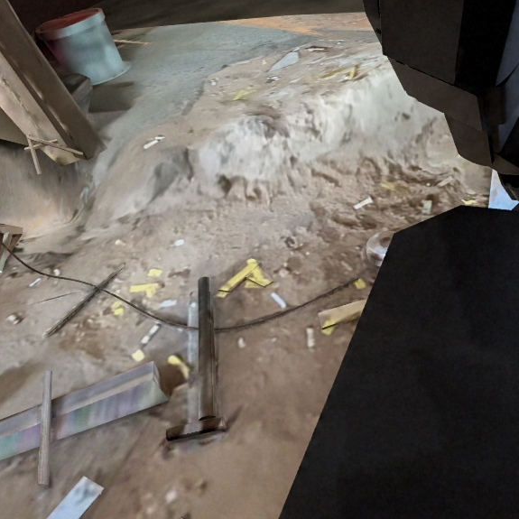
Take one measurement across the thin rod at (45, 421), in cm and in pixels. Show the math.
Real size ~ 15.3 cm
Edges: (42, 486), (49, 371)
Size in pixels = sqrt((49 - 42)**2 + (486 - 371)**2) = 115 px
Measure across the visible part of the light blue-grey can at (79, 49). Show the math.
Real size ~ 17.2 cm
Edges: (56, 58), (111, 37)
Size in pixels = sqrt((111 - 56)**2 + (58 - 37)**2) = 59 px
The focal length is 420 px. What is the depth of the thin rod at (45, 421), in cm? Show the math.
Distance = focal length * real size / size in pixels = 420 * 15.3 / 115 = 55.9 cm
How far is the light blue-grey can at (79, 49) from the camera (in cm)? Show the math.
Distance = focal length * real size / size in pixels = 420 * 17.2 / 59 = 122.4 cm
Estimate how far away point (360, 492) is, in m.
0.29
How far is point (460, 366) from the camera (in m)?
0.34
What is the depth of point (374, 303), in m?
0.41
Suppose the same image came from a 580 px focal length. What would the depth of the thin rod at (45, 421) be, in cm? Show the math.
Distance = focal length * real size / size in pixels = 580 * 15.3 / 115 = 77.2 cm
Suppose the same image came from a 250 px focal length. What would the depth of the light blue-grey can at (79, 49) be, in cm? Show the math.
Distance = focal length * real size / size in pixels = 250 * 17.2 / 59 = 72.9 cm
